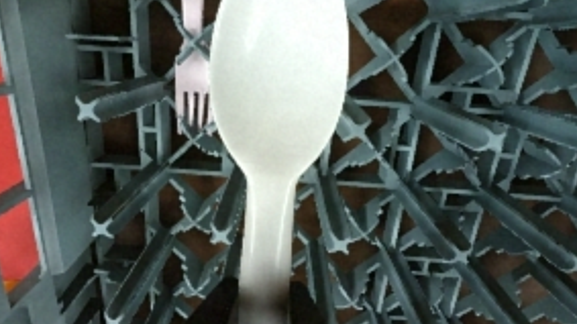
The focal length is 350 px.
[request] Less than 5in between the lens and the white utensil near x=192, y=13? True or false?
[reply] False
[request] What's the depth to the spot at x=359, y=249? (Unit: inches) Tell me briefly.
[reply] Relative to the camera, the spot at x=359, y=249 sits at a depth of 10.3in.
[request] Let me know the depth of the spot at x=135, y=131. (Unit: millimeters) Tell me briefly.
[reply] The range from the camera to the spot at x=135, y=131 is 231mm.
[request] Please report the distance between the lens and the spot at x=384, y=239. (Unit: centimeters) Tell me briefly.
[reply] Looking through the camera, the spot at x=384, y=239 is about 25.3cm away.
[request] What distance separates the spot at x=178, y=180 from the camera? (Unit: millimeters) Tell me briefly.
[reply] The range from the camera to the spot at x=178, y=180 is 225mm.
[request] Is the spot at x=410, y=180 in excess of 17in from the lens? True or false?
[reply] False
